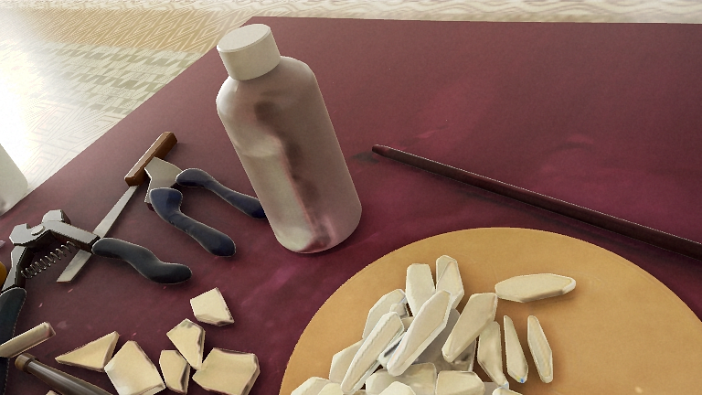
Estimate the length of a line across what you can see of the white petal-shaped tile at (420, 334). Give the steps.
True size ≈ 1.3 cm
Endpoints: (409, 327), (432, 341)
Size in pixels = √((432 - 409)² + (341 - 327)²) = 27 px
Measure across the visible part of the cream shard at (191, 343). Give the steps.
True size ≈ 1.7 cm
Endpoints: (180, 353), (204, 334)
Size in pixels = √((204 - 180)² + (353 - 334)²) = 31 px
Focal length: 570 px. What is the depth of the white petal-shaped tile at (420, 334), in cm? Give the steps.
Depth = focal length · true size / size in pixels = 570 · 1.3 / 27 = 27.4 cm
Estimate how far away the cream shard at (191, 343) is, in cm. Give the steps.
Depth = focal length · true size / size in pixels = 570 · 1.7 / 31 = 31.3 cm
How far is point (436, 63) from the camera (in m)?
0.525
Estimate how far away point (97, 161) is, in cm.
54.9
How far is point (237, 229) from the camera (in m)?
0.415
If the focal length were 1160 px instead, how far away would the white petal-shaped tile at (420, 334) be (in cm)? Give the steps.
Depth = focal length · true size / size in pixels = 1160 · 1.3 / 27 = 55.9 cm
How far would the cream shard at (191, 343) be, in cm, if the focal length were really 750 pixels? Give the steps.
Depth = focal length · true size / size in pixels = 750 · 1.7 / 31 = 41.1 cm
